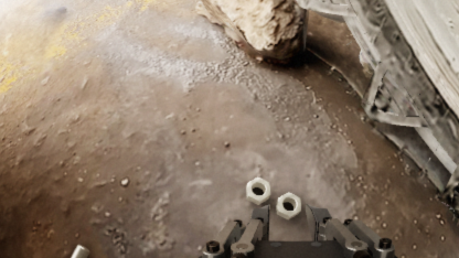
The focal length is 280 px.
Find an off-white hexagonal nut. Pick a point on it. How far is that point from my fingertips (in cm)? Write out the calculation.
Where the fingertips would meet: pixel (287, 206), depth ≈ 22.7 cm
Off-white hexagonal nut: pixel (298, 207), depth ≈ 23.2 cm
Ahead = object depth - fingertip depth = 23.2 - 22.7 = 0.5 cm
Right of the fingertips ≈ 1.0 cm
Down from the fingertips ≈ 0.3 cm
Straight-line distance = √(ahead² + right² + down²) = √(0.5² + 1.0² + 0.3²) = 1.2 cm
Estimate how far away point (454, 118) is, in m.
0.22
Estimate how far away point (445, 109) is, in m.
0.22
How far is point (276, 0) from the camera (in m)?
0.30
